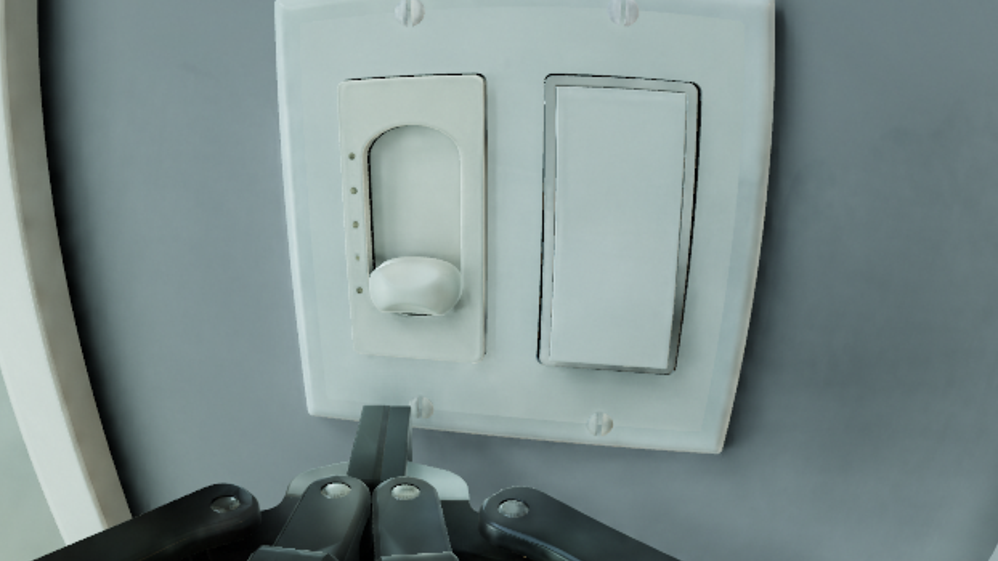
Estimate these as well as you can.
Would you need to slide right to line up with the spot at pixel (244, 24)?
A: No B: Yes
A

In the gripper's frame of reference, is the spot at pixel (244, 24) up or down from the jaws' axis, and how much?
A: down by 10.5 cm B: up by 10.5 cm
B

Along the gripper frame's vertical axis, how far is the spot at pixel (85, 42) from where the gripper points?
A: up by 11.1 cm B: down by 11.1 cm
A

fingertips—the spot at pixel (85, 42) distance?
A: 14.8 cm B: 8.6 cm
A

